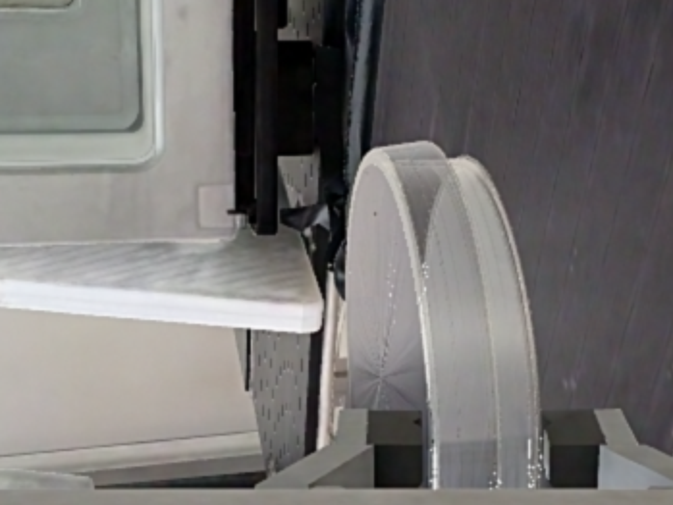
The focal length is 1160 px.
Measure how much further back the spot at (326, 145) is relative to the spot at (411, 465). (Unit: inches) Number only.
13.4
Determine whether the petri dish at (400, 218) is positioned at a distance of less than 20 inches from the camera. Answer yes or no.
yes
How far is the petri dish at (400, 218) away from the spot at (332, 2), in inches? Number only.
13.1
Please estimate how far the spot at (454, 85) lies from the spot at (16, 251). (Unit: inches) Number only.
12.0
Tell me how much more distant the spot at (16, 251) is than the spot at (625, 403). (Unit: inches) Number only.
13.3
